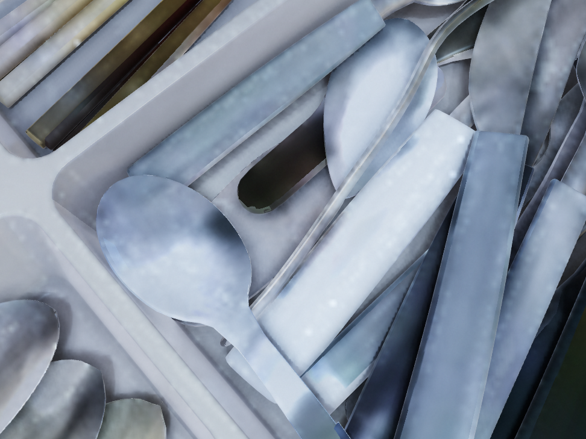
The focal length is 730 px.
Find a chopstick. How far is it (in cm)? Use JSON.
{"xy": [20, 80], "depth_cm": 23.8}
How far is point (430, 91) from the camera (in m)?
0.224
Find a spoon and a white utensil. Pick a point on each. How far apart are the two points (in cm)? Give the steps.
Spoon: pixel (356, 21), depth ≈ 22.3 cm
White utensil: pixel (342, 261), depth ≈ 20.4 cm
Gap across the image ≈ 7.3 cm
Depth gap = 22.3 - 20.4 = 1.9 cm
Total distance = √(gap across the image² + depth gap²) = √(7.3² + 1.9²) = 7.5 cm
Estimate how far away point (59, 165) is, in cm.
19.1
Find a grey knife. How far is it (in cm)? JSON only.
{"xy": [457, 381], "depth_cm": 17.8}
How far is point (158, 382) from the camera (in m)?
0.194
